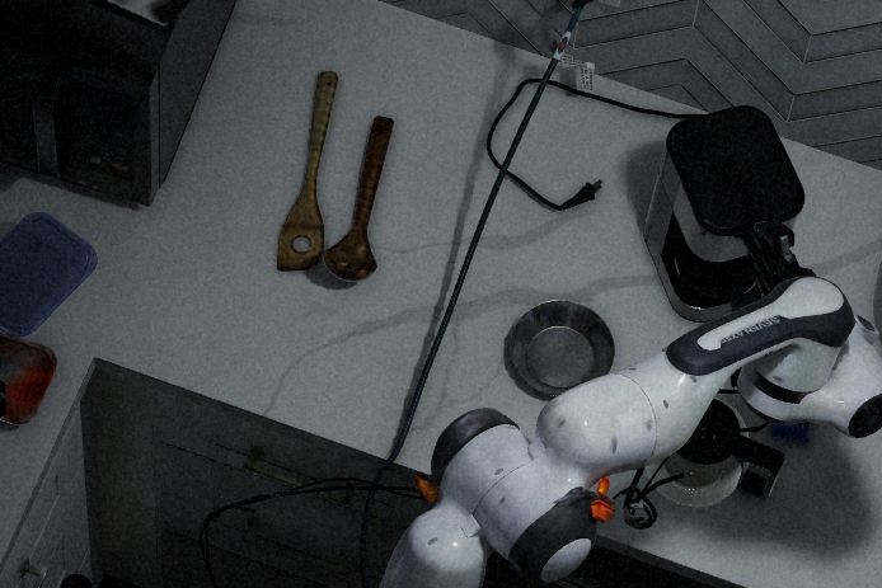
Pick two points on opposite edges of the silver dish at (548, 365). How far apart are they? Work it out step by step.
Physical size ≈ 13.3 cm
Opposite edges: (513, 365), (605, 324)
Size in the image = √((605 − 513)² + (365 − 324)²) = 101 px
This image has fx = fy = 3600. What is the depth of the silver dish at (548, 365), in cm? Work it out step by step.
Distance = focal length × physical size / size in the image = 3600 × 13.3 / 101 = 474.1 cm
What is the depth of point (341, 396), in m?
4.563
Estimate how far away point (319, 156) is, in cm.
470.6
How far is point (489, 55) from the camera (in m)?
4.803
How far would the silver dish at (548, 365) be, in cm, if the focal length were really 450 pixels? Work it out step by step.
Distance = focal length × physical size / size in the image = 450 × 13.3 / 101 = 59.3 cm
